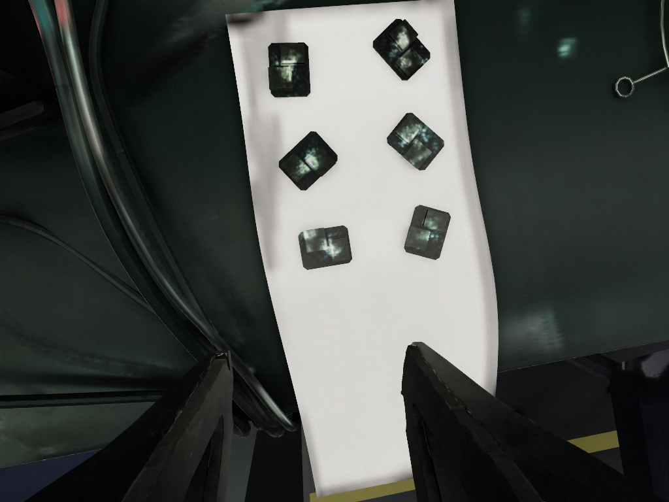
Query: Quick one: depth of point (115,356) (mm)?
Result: about 171 mm
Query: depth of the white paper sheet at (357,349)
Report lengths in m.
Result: about 0.176 m
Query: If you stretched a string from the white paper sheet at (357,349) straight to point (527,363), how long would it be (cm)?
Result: about 7.8 cm
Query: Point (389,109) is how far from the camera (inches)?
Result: about 6.7 in
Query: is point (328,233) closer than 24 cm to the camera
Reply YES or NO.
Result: YES
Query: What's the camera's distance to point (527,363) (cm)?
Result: about 18.8 cm
